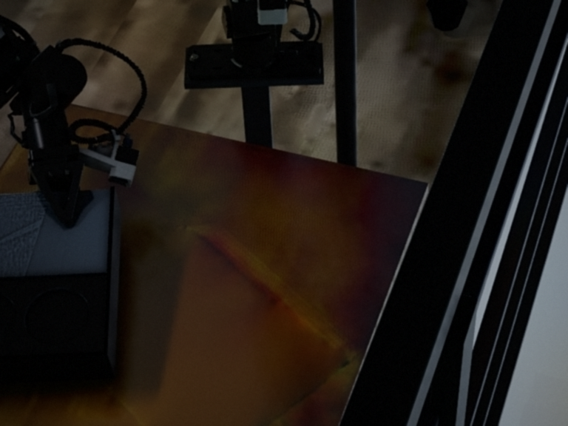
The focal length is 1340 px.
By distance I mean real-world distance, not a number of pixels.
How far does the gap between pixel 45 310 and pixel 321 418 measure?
0.364 meters

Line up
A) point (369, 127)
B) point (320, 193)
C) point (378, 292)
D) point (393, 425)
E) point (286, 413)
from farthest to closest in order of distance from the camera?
point (369, 127) > point (320, 193) > point (378, 292) > point (286, 413) > point (393, 425)

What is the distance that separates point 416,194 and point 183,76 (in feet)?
4.450

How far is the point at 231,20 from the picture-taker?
191.5 cm

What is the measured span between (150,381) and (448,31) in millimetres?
1733

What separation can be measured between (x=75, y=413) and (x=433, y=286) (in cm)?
50.4

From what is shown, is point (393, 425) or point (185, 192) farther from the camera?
point (185, 192)

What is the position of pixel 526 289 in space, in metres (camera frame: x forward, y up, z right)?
(2.349, -0.134, 0.425)

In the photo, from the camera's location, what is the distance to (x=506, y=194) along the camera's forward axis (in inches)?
69.95

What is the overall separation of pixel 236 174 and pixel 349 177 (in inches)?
6.27

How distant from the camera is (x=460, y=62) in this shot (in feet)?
10.181

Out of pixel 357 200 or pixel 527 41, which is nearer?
pixel 527 41

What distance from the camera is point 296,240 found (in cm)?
180.5

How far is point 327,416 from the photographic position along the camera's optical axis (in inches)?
63.75

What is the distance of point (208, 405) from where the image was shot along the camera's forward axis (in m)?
1.637

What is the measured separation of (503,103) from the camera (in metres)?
1.571

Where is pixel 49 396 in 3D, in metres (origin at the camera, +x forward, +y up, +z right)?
(1.655, -0.226, -0.288)

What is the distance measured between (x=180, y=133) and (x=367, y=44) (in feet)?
4.233

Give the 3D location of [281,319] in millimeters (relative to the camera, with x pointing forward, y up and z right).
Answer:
(1718, -137, -3)

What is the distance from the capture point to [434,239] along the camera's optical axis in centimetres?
143.6

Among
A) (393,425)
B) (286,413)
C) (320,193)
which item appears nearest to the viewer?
(393,425)

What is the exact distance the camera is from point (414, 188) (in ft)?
6.099

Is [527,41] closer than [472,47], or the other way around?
[527,41]
